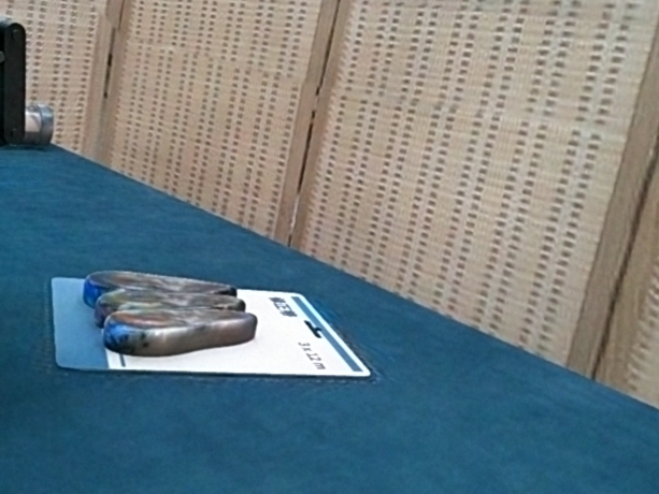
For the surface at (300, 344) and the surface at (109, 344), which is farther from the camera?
The surface at (300, 344)
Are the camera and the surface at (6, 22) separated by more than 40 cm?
No
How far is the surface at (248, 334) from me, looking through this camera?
~43.2 cm
